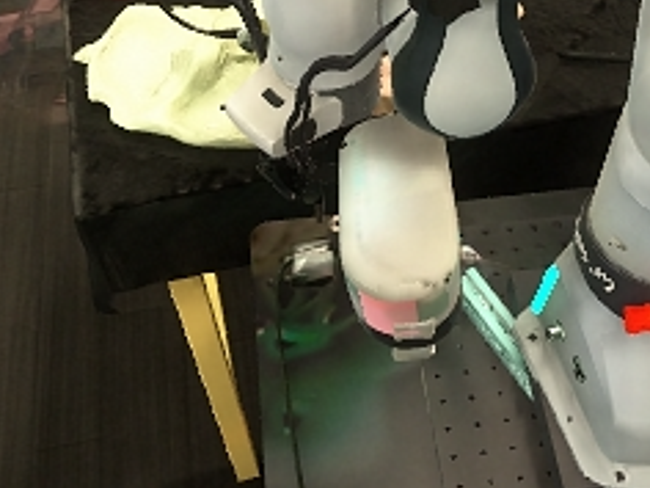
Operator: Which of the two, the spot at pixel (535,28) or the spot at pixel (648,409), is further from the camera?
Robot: the spot at pixel (535,28)
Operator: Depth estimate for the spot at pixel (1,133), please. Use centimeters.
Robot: approximately 212.5 centimeters
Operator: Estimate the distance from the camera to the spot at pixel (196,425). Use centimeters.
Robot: approximately 162.5 centimeters
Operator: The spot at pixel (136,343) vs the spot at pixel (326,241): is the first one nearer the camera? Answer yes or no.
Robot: no
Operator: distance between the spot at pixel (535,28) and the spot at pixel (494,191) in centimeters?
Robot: approximately 21.5 centimeters
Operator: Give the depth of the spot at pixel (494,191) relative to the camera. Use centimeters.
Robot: approximately 94.2 centimeters
